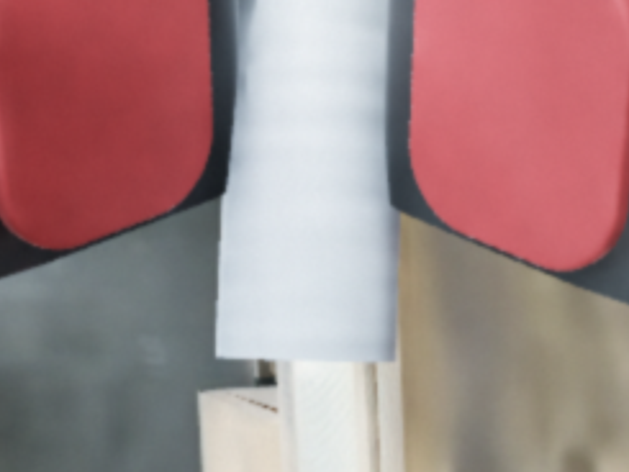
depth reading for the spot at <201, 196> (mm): 146
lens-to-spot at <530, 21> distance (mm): 118
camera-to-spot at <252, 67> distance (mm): 146
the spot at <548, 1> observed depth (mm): 115
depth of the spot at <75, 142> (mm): 126
